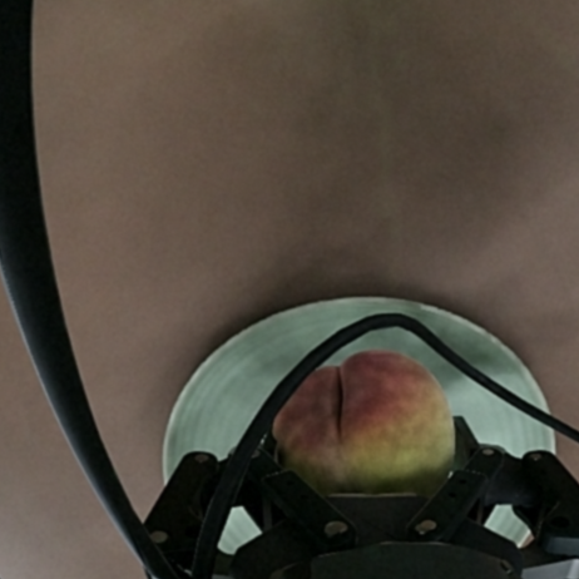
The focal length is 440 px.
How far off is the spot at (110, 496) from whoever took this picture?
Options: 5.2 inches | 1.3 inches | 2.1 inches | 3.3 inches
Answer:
2.1 inches
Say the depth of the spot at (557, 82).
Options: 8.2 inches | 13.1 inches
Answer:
8.2 inches
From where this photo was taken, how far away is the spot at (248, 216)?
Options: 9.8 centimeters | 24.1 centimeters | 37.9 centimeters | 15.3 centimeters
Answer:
24.1 centimeters
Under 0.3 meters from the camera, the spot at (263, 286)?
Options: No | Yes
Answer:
Yes
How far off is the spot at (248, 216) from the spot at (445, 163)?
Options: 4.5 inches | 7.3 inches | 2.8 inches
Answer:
4.5 inches
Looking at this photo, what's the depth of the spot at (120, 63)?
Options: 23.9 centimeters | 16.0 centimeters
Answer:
23.9 centimeters
